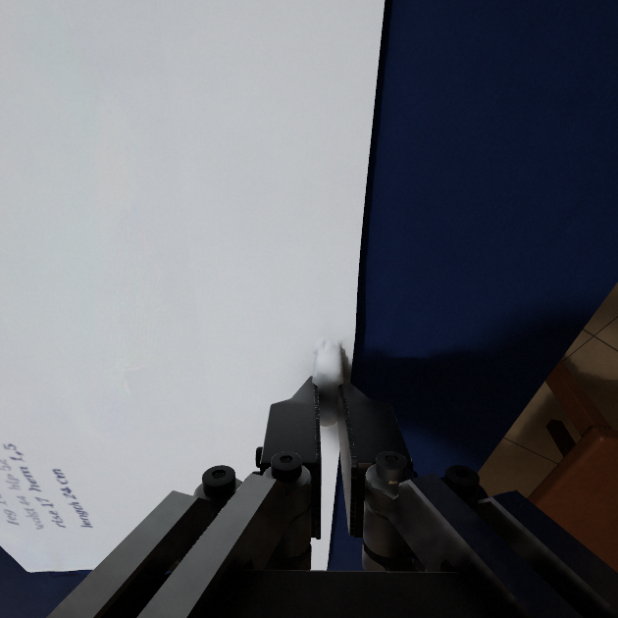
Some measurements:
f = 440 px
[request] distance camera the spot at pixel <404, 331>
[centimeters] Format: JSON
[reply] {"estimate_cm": 15.7}
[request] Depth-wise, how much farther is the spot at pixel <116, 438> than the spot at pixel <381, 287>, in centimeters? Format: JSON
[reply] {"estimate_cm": 3.9}
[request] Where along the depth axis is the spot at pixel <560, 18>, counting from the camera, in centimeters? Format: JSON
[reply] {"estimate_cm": 10.5}
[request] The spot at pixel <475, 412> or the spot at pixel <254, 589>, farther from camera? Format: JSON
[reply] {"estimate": "spot at pixel <475, 412>"}
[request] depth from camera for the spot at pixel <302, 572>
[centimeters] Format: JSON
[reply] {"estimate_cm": 6.5}
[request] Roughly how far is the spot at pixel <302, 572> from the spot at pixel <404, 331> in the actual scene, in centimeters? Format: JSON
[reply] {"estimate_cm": 10.3}
